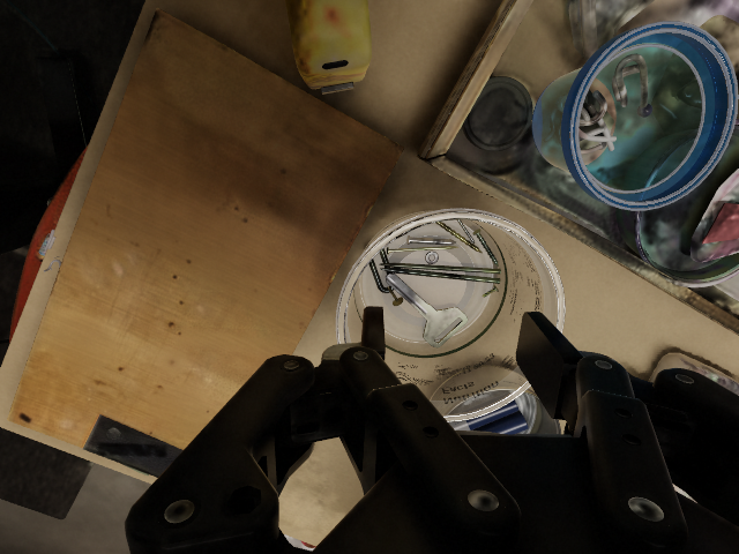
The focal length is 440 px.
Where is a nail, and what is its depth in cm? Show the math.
Location: (394, 264)
Edges: (379, 264), (500, 271)
Size in pixels = √((500 - 379)² + (271 - 264)²) = 121 px
Real size ≈ 7.8 cm
Depth = focal length × real size / size in pixels = 440 × 7.8 / 121 = 28.4 cm
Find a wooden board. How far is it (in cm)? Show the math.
Location: (244, 212)
Edges: (79, 212), (303, 333)
Size in pixels = √((303 - 79)² + (333 - 212)²) = 255 px
Real size ≈ 13.9 cm
Depth = focal length × real size / size in pixels = 440 × 13.9 / 255 = 24.0 cm
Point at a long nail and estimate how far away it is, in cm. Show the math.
Location: (463, 276)
Edges: (380, 268), (501, 281)
Size in pixels = √((501 - 380)² + (281 - 268)²) = 122 px
Real size ≈ 7.9 cm
Depth = focal length × real size / size in pixels = 440 × 7.9 / 122 = 28.5 cm
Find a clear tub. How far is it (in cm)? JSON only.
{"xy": [469, 387], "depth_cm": 25.4}
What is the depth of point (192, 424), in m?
0.282
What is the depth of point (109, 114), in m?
0.241
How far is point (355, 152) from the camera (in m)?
0.235
